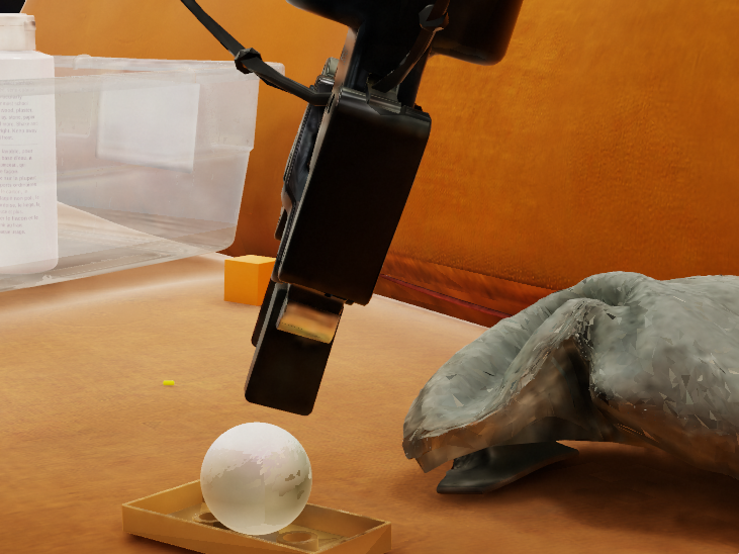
Estimate the distance between the camera and the spot at pixel 384,45. (Unit: centimetres) Just the number.
Answer: 48.1
Estimate the distance between the camera and the spot at pixel 7,333. (Unit: centimetres) Just the number.
Answer: 87.9
Estimate the distance between the camera and the spot at pixel 276,128. (Unit: centimetres) Just the number.
Answer: 118.4
Estimate the distance between the camera and the spot at pixel 637,540. (Unit: centimetres) Just the number.
Answer: 54.3
Estimate the distance between the camera and the spot at pixel 632,210. (Unit: centimetres) Just the number.
Answer: 82.8
Estimate the distance between the camera and the spot at pixel 250,262. (Unit: centimetres) Just the number.
Answer: 94.9
What's the camera depth reading for the spot at pixel 510,547 (centimetres)? Just the number.
Answer: 53.8
